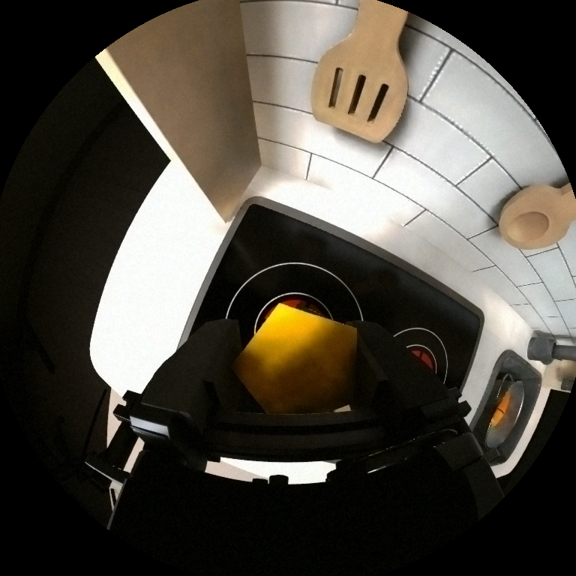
If you measured straight from the wooden slotted spatula at (328, 111) to the yellow block at (283, 355) with a ruler, what would you get in inches?
Answer:
4.2
Give me the range from the camera to point (178, 351). (in inches)
Answer:
2.0
So how far away from us is the wooden spoon at (514, 234) in this picture in inches?
Answer:
2.7
Estimate, in the real 3D scene, the distance from the wooden spoon at (514, 234) to point (447, 136). (in inches)
Answer:
2.8
